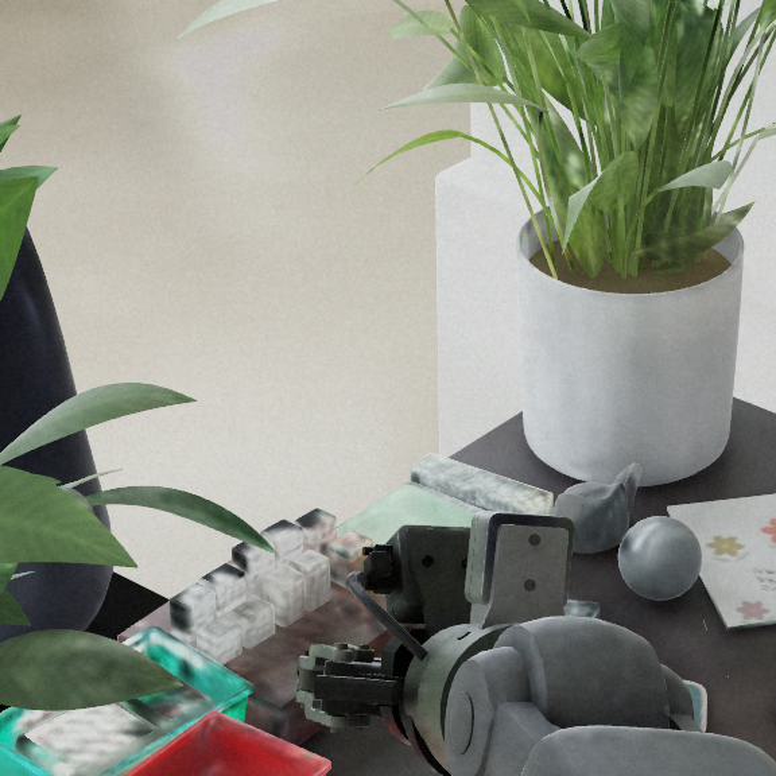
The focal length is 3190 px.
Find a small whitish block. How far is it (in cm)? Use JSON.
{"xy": [286, 602], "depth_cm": 200.0}
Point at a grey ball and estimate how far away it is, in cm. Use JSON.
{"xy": [660, 571], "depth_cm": 207.4}
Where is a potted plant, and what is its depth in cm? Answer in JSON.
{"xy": [600, 305], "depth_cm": 215.0}
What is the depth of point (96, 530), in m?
1.493
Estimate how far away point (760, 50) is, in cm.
216.3
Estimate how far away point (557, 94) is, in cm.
221.8
